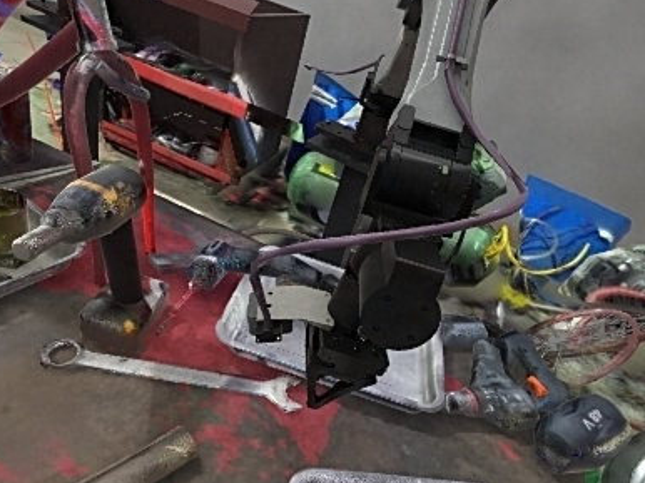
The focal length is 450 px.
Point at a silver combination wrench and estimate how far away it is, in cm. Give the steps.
Position in the image: (281, 380)
Edges: (40, 348), (285, 392)
Apparent size = sqrt((285 - 40)^2 + (392 - 348)^2) = 249 px
True size: about 30.8 cm
Distance = focal length * true size / apparent size = 450 * 30.8 / 249 = 55.7 cm
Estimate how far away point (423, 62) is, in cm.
37.1
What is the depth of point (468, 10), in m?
0.383
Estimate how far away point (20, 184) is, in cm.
81.0
